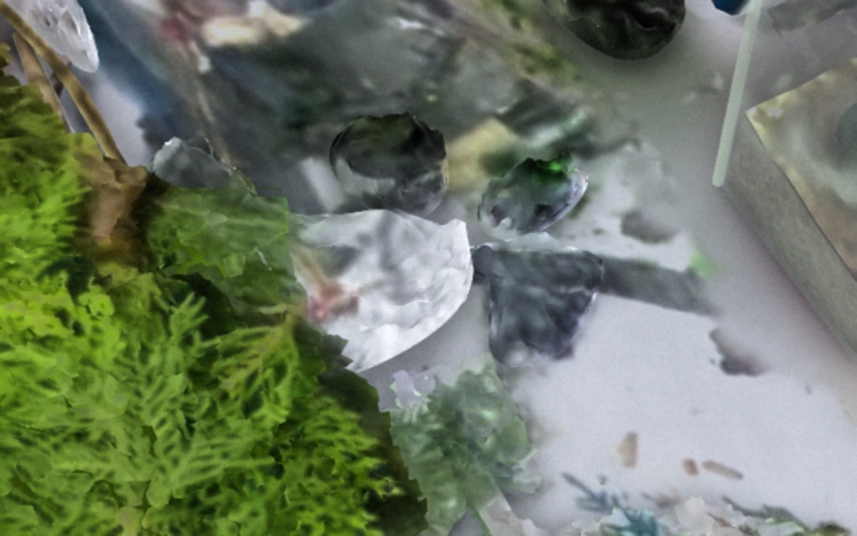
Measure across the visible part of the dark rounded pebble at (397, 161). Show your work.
True span ~ 3.9 cm
Edge pixels: (329, 150), (448, 170)
Span in pixels = sqrt((448 - 329)**2 + (170 - 150)**2) = 121 px
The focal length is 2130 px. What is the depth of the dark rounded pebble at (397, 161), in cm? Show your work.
Depth = focal length * true span / span in pixels = 2130 * 3.9 / 121 = 68.7 cm
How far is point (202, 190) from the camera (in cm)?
63.8
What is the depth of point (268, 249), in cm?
63.0
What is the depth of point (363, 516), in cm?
58.6
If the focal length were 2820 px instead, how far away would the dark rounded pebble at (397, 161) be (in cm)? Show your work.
Depth = focal length * true span / span in pixels = 2820 * 3.9 / 121 = 90.9 cm
